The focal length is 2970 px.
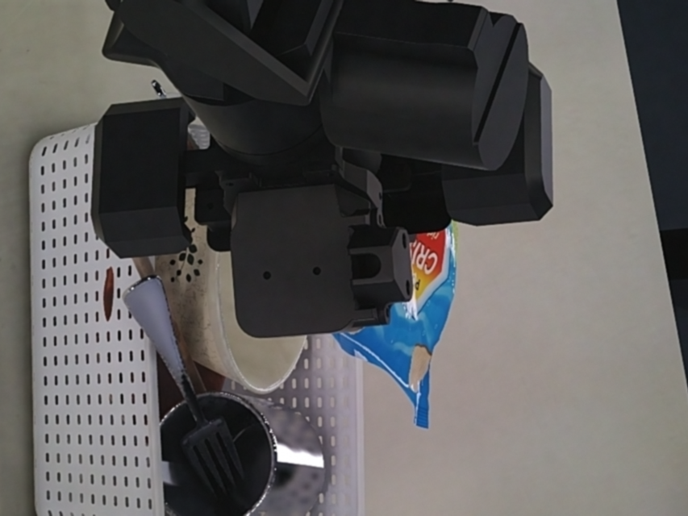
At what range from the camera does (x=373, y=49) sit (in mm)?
1060

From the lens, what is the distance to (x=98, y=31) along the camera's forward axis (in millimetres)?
1482

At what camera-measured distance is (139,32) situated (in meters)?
1.045

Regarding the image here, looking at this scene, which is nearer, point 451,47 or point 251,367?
point 451,47

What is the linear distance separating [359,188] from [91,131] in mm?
295

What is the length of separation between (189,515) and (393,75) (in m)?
0.429

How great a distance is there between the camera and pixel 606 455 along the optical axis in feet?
5.877

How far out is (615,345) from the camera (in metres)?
1.807

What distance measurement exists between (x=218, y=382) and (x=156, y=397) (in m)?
0.143

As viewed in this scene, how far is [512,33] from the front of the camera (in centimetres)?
107.9

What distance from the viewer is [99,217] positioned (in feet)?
3.932

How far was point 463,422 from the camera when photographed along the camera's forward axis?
168.6 cm

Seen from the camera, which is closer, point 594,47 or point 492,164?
point 492,164

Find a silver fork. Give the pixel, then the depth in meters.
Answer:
[156, 321], 1.343 meters

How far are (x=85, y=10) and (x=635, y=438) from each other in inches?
20.20

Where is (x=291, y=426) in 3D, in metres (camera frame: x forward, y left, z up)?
(1.441, 0.025, -0.082)

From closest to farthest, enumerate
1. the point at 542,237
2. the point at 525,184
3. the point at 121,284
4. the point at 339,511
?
the point at 525,184
the point at 121,284
the point at 339,511
the point at 542,237

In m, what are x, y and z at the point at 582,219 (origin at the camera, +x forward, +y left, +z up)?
(1.790, -0.144, 0.023)
